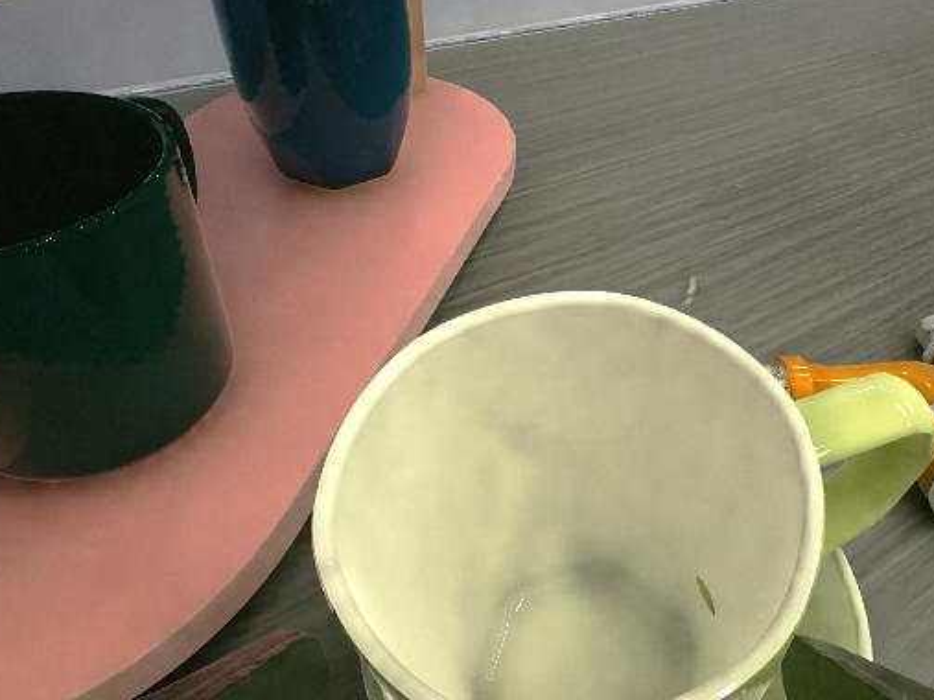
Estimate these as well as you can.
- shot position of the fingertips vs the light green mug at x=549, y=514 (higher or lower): lower
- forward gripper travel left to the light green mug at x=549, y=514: 62 millimetres
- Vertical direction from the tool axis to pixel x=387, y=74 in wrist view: up
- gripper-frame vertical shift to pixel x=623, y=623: down by 66 millimetres
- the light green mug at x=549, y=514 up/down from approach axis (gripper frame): down by 36 millimetres
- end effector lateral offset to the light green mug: left by 2 millimetres
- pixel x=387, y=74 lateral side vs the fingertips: left
